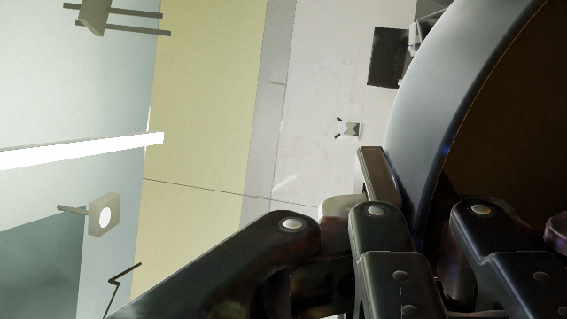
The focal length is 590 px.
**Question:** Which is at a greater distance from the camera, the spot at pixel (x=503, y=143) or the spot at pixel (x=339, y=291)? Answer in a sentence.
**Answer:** That would be the spot at pixel (x=503, y=143).

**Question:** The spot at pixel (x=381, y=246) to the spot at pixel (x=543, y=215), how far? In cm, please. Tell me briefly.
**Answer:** 14.3 centimetres or so.

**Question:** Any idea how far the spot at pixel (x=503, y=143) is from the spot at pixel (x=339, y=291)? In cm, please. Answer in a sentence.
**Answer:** I get 11.3 centimetres.

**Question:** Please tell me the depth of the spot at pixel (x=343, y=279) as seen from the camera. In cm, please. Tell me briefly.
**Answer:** Maybe 12.3 centimetres.

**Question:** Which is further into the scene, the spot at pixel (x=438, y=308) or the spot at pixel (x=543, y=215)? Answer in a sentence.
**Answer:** The spot at pixel (x=543, y=215), it's more distant.

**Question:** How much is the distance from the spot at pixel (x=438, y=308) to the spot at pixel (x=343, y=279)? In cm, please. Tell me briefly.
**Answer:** Close to 3.5 centimetres.

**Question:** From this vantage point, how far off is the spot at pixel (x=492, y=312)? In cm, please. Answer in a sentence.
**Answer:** The camera is 10.1 centimetres from the spot at pixel (x=492, y=312).

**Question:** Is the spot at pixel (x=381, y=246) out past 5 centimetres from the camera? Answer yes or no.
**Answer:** yes

